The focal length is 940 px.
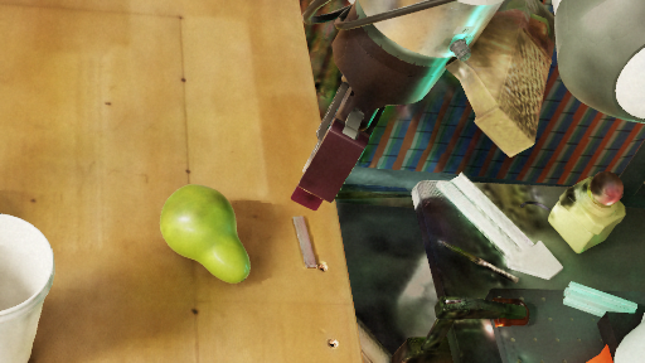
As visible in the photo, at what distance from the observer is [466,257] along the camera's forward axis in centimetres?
103.8

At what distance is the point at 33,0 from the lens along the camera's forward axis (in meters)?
1.015

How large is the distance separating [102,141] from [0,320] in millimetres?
304

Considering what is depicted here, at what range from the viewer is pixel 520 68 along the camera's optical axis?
1.998 ft

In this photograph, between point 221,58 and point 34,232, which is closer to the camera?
point 34,232

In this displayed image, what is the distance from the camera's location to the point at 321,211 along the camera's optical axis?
0.910 meters

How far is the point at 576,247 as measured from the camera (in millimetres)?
1077

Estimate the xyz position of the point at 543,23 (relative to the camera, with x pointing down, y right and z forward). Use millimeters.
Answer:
(-108, 151, 641)

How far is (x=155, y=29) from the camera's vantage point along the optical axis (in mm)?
1030

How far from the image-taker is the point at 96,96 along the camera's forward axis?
943 millimetres

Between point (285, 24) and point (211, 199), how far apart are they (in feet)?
1.135

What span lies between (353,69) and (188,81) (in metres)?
0.405

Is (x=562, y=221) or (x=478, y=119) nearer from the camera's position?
(x=478, y=119)

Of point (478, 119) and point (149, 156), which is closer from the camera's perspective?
point (478, 119)

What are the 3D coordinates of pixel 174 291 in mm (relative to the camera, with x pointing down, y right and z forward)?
(95, -128, 811)

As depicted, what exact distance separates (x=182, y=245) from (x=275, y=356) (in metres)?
0.123

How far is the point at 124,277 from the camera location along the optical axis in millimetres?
809

